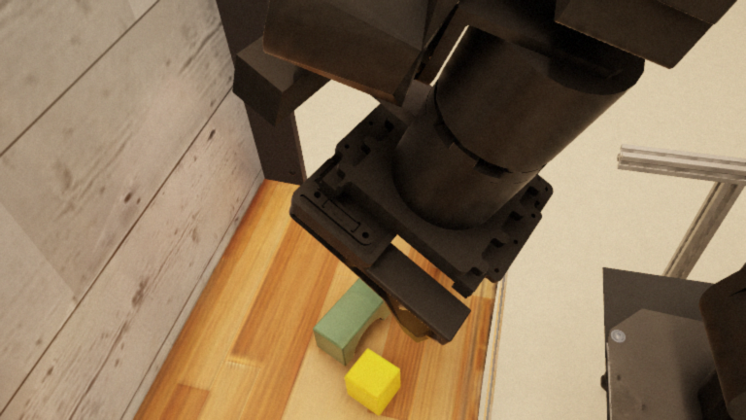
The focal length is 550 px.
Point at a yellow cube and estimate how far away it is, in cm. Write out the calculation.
Position in the image: (369, 382)
Edge pixels: (352, 366), (393, 395)
Apparent size = √((393 − 352)² + (395 − 366)²) = 50 px
Actual size ≈ 3.8 cm
Distance = focal length × actual size ÷ apparent size = 550 × 3.8 ÷ 50 = 41.8 cm
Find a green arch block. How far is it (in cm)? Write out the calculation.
Position in the image: (345, 325)
Edge pixels: (332, 306), (363, 334)
Apparent size = √((363 − 332)² + (334 − 306)²) = 42 px
Actual size ≈ 3.2 cm
Distance = focal length × actual size ÷ apparent size = 550 × 3.2 ÷ 42 = 41.9 cm
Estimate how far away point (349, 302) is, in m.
0.43
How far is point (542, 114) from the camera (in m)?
0.18
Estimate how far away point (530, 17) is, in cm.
17.1
